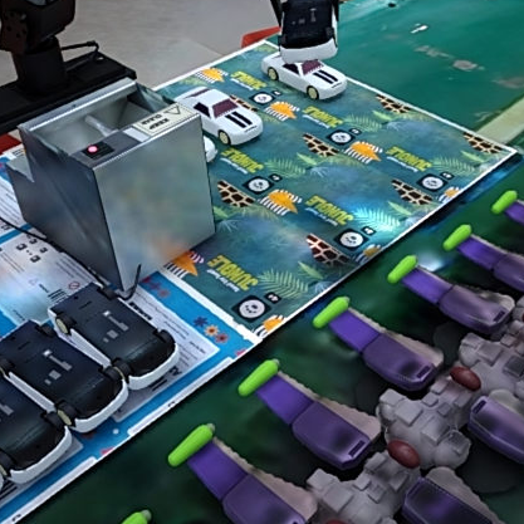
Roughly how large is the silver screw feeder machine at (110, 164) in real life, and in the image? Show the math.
True size ≈ 17.9 cm
Edges: (81, 98), (157, 269)
Size in the image = √((157 − 81)² + (269 − 98)²) = 187 px
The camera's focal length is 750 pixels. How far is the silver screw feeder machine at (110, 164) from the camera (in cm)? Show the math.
Depth = focal length × true size ÷ size in the image = 750 × 17.9 ÷ 187 = 71.8 cm
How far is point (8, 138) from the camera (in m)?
1.440
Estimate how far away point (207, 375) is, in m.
0.649
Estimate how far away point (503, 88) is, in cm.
104.9
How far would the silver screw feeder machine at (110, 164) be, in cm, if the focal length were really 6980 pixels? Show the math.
Depth = focal length × true size ÷ size in the image = 6980 × 17.9 ÷ 187 = 668.1 cm
